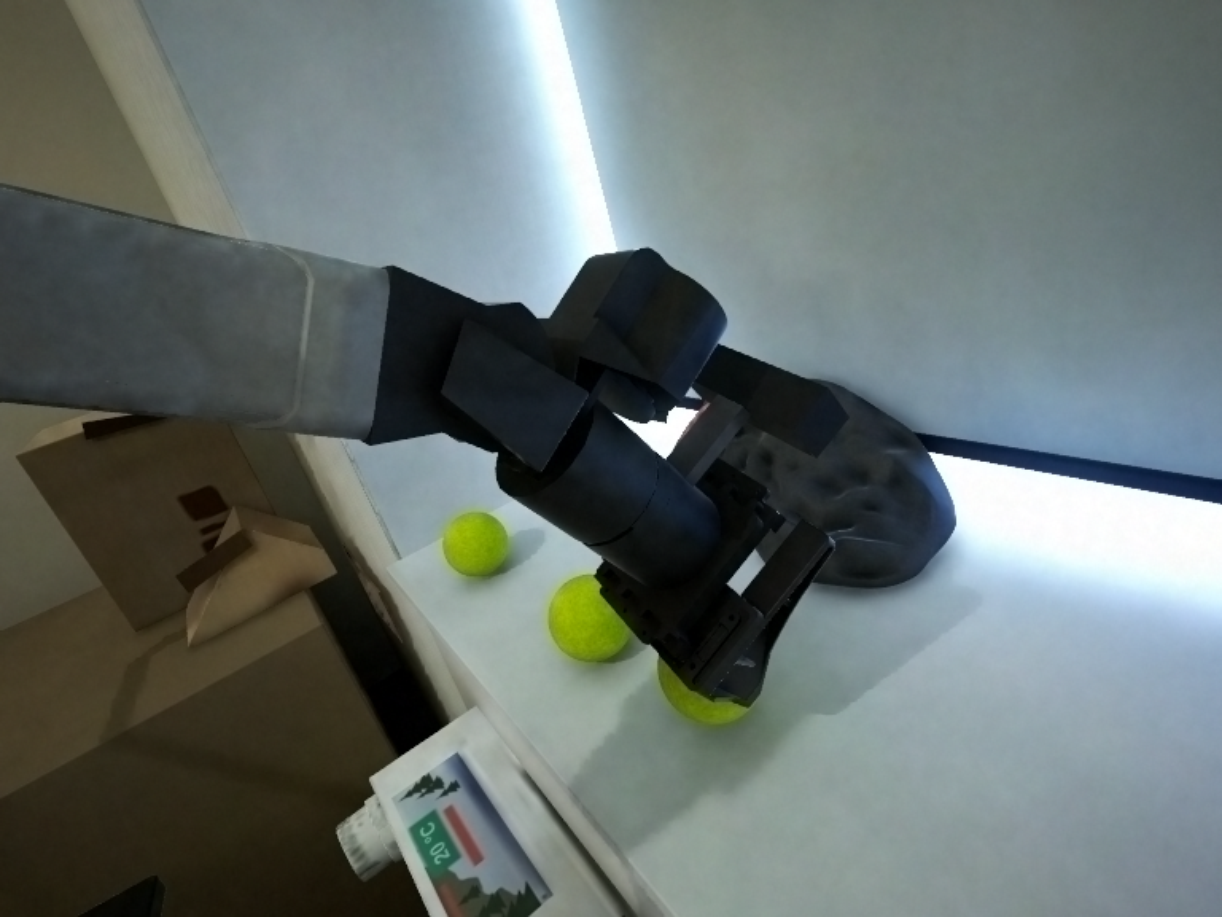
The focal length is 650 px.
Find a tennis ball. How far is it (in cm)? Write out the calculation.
Pixel: (470, 532)
Endpoints: (442, 544), (507, 544)
Size in the image = 507 - 442 = 65 px
Physical size ≈ 6.4 cm
Distance from the camera = focal length · physical size / size in the image = 650 · 6.4 / 65 = 64.0 cm
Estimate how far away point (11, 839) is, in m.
0.80
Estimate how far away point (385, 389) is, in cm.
20.7
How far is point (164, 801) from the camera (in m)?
0.88
